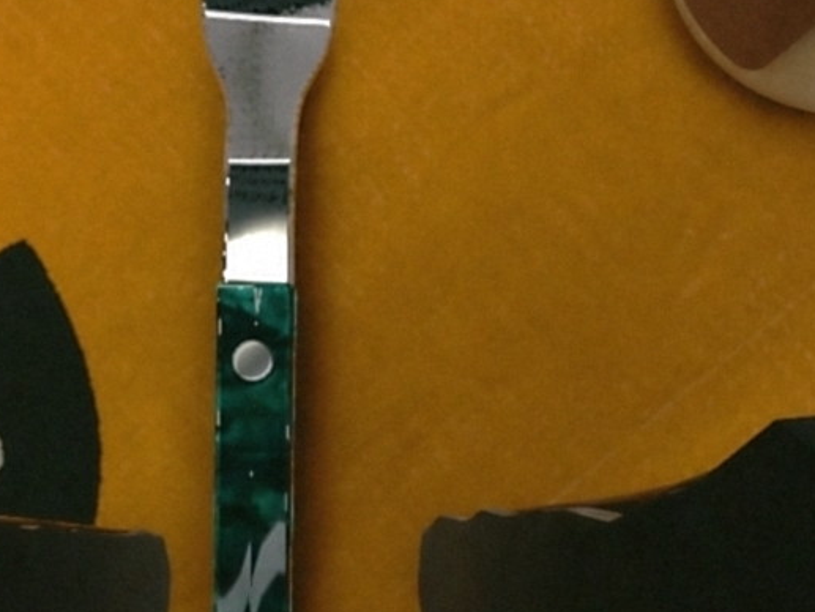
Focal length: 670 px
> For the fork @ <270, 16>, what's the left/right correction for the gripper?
left by 0.5 cm
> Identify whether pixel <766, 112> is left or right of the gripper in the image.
right
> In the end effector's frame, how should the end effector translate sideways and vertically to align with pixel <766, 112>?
right by 8.5 cm, then up by 4.3 cm
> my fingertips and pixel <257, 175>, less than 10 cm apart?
yes
